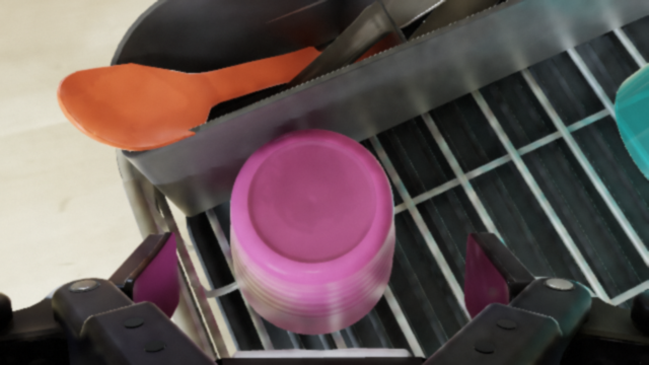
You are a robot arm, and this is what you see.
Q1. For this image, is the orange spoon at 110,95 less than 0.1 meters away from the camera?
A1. no

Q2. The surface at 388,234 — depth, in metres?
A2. 0.20 meters

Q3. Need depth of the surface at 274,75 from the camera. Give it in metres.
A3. 0.24 meters

